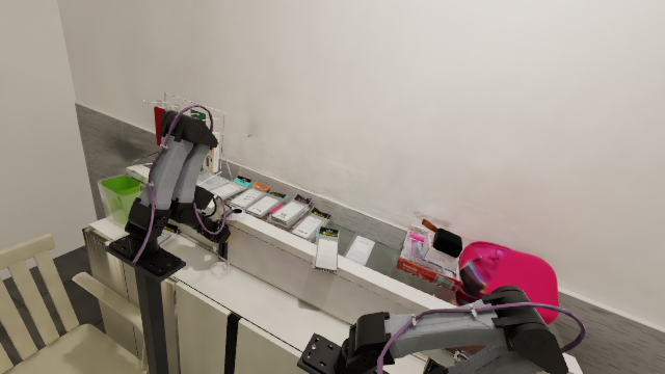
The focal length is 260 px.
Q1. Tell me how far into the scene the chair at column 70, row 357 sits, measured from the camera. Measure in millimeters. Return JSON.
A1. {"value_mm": 1054}

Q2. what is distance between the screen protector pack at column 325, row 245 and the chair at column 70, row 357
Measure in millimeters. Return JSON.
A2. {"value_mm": 1131}

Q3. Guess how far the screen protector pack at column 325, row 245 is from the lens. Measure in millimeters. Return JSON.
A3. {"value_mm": 948}

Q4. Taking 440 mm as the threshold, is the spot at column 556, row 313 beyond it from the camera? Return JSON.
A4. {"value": true}

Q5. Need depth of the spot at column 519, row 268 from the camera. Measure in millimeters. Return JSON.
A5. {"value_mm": 862}

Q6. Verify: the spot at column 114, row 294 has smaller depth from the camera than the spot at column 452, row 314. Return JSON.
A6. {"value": false}

